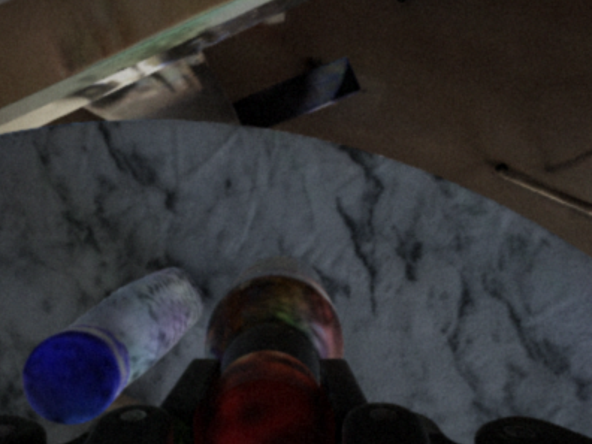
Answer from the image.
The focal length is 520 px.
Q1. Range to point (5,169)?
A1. Seen from the camera, point (5,169) lies at a depth of 33.9 cm.

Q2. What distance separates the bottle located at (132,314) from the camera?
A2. The depth of the bottle located at (132,314) is 23.0 cm.

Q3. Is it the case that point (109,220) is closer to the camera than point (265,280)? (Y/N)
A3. N

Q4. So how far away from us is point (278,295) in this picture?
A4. In camera coordinates, point (278,295) has a depth of 16.5 cm.

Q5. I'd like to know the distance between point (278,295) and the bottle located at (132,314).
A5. The 3D distance between point (278,295) and the bottle located at (132,314) comes to 9.5 cm.

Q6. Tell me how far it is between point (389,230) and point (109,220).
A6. The estimated distance from point (109,220) to point (389,230) is 18.4 cm.

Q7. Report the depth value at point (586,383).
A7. The depth of point (586,383) is 34.2 cm.

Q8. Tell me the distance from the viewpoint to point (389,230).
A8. Along the camera's viewing axis, point (389,230) is 34.1 cm out.

